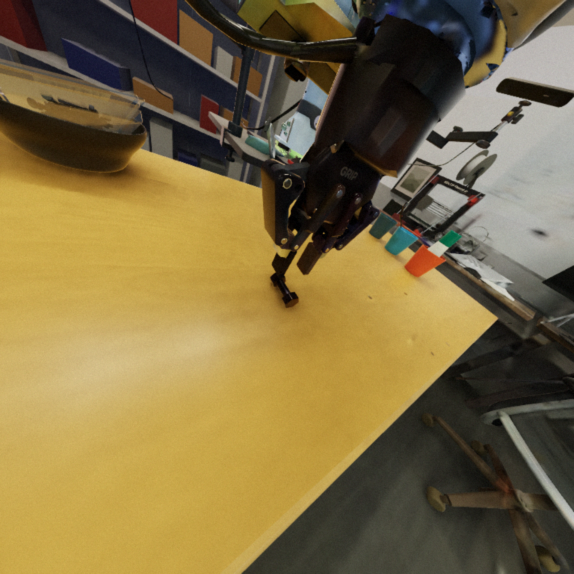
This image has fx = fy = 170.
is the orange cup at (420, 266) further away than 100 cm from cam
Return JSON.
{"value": false}
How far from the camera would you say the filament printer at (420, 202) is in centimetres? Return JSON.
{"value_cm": 152.9}
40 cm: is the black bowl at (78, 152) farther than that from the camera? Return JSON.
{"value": false}
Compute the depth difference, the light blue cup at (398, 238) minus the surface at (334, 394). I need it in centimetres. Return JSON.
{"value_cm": 43.0}
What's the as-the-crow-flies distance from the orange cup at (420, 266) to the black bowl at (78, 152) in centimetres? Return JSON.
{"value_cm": 75.5}
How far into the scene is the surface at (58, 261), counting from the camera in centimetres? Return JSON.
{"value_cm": 14.7}
